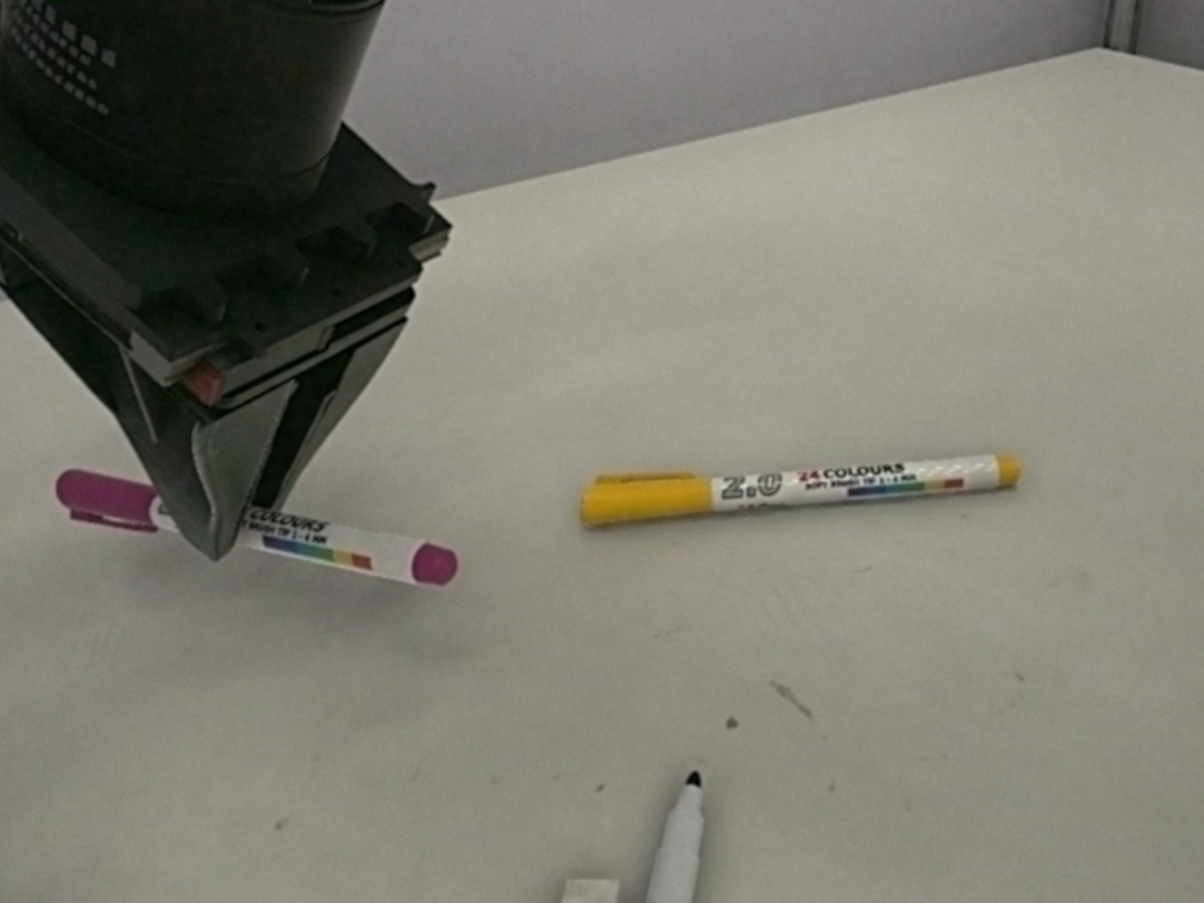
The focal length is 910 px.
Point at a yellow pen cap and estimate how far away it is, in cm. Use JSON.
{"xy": [614, 495], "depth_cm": 29.1}
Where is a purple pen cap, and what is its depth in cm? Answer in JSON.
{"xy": [99, 493], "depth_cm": 25.8}
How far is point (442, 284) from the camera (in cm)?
47.8
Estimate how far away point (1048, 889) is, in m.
0.18
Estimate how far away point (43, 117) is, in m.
0.16
